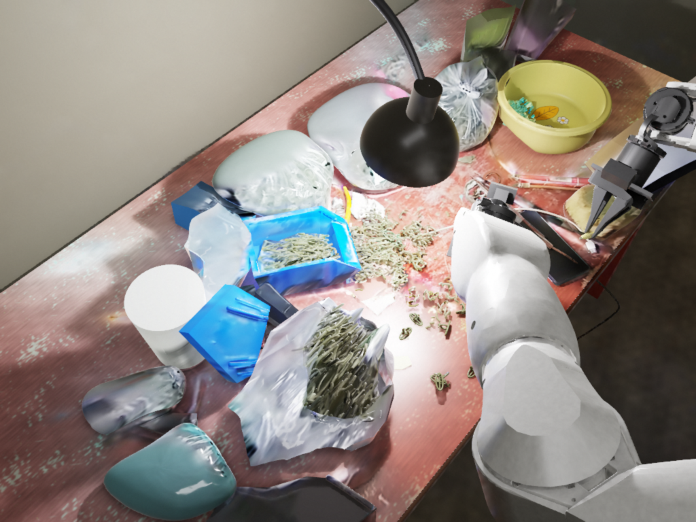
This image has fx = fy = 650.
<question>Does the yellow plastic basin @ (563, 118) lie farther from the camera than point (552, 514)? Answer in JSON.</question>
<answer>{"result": true}</answer>
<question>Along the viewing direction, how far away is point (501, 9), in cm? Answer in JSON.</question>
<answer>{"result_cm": 140.2}</answer>
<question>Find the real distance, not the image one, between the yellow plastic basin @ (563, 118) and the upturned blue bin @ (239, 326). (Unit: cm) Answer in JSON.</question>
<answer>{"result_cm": 85.3}</answer>
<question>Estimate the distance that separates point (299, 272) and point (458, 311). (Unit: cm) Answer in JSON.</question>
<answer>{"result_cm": 27.8}</answer>
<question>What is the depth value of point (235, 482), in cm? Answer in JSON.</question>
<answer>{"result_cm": 93.0}</answer>
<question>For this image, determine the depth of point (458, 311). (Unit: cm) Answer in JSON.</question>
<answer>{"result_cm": 110.8}</answer>
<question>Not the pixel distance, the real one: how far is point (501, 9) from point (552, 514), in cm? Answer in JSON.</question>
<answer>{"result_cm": 120.4}</answer>
